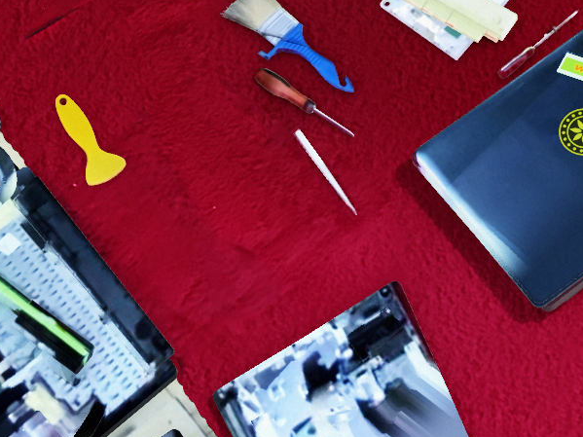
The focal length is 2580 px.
please estimate depth for the green black cylinder near <28, 321>
Answer: Approx. 3.02 meters.
Depth to the laptop near <551, 307>, please.
Answer: Approx. 2.90 meters.
How much distance lies between the green black cylinder near <28, 321> and the laptop near <551, 307>, point to point?
Answer: Approx. 0.61 meters.
From the camera, how far is pixel <420, 37>?
Answer: Approx. 3.12 meters.
the depth at pixel <242, 70>?
Answer: Approx. 3.13 meters.
Could you estimate how far pixel <497, 274> is from the camera?
Answer: Approx. 3.00 meters.
